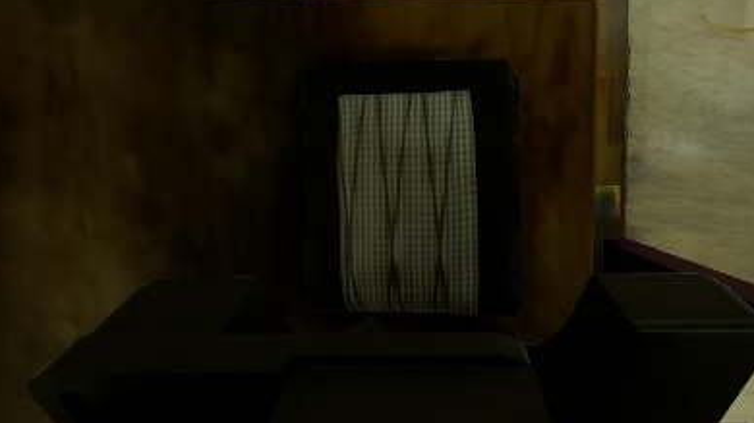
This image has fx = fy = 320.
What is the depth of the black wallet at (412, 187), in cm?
13.5
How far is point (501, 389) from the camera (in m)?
0.04
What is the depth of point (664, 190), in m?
0.91
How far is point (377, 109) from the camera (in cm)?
13.2
